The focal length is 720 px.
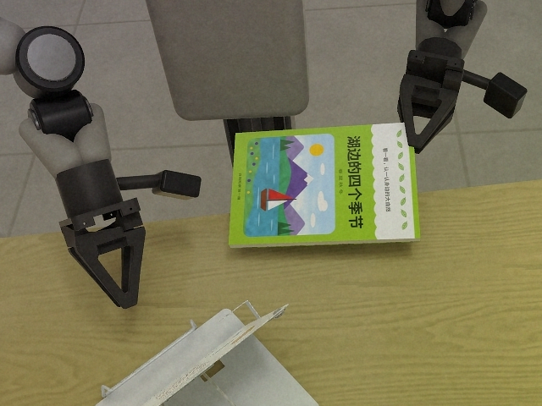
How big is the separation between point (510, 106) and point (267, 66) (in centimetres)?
29.1

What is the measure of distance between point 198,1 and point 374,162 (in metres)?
0.27

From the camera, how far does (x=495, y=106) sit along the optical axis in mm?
862

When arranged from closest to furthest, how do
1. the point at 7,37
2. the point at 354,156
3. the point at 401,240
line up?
the point at 7,37 → the point at 401,240 → the point at 354,156

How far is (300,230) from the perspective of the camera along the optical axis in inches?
31.61

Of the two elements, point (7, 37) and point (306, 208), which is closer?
point (7, 37)

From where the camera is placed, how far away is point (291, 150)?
852 mm

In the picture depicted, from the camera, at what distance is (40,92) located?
0.69 m

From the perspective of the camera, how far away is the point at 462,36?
34.30 inches

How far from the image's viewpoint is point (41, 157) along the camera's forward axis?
70.0cm

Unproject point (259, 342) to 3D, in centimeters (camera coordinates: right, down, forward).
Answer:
(-1.2, 15.1, 77.5)

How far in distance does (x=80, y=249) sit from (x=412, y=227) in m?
0.35

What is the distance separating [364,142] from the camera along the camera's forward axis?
0.84 meters

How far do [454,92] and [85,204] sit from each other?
0.43 meters

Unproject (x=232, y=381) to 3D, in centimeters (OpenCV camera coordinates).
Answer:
(-4.0, 18.7, 75.0)

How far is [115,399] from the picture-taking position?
74.9 cm

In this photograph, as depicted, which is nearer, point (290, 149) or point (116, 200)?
point (116, 200)
